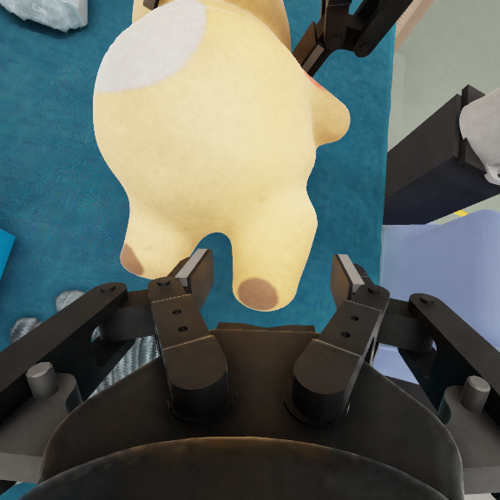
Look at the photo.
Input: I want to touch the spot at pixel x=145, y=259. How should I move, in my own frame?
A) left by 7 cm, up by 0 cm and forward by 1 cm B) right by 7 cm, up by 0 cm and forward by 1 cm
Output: A) left by 7 cm, up by 0 cm and forward by 1 cm
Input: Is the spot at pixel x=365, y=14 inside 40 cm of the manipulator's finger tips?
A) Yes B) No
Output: A) Yes
